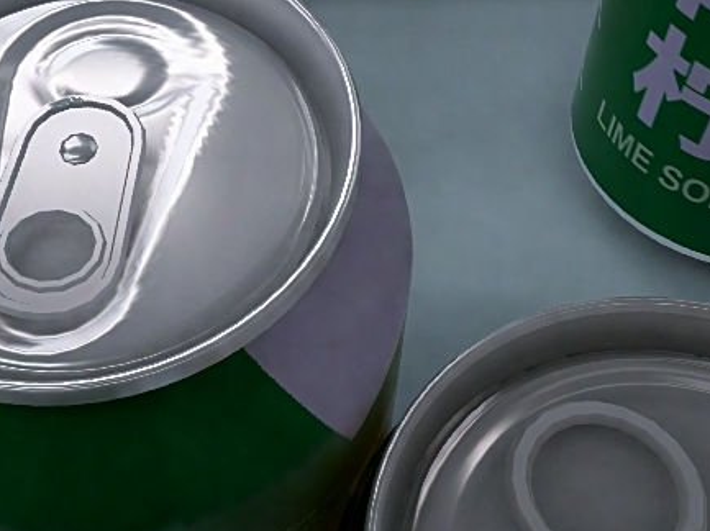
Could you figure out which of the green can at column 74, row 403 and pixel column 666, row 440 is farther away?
Pixel column 666, row 440
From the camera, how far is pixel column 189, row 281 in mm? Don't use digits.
One hundred millimetres
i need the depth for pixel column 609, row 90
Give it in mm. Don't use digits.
Two hundred fifteen millimetres
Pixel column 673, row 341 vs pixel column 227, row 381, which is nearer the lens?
Pixel column 227, row 381
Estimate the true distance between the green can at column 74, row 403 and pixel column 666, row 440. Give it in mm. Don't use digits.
Fifty-nine millimetres
